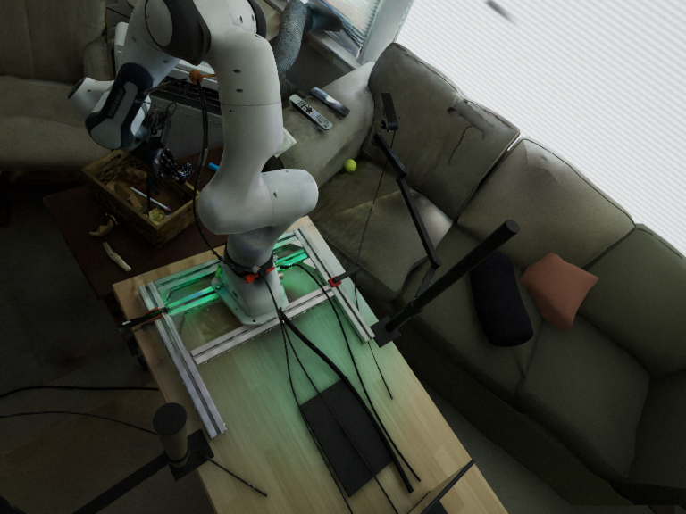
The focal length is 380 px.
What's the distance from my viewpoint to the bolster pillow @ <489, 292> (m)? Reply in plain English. The camera is 1.61 meters from the bolster pillow @ <489, 292>.
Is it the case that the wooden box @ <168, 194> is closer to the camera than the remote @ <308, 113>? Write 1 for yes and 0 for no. 1
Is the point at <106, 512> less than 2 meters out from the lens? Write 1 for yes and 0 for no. 1
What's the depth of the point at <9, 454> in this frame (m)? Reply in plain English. Around 1.30 meters.
